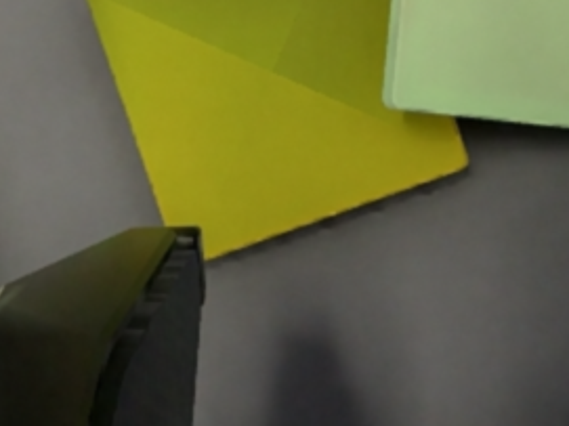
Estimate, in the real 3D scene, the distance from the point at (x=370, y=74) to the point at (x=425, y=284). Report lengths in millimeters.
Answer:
roughly 19 mm
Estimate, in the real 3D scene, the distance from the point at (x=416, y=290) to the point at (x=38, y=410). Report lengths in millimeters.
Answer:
roughly 73 mm
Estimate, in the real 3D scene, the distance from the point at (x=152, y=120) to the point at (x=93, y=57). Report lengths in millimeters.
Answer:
roughly 9 mm
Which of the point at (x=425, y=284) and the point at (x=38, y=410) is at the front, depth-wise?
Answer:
the point at (x=38, y=410)
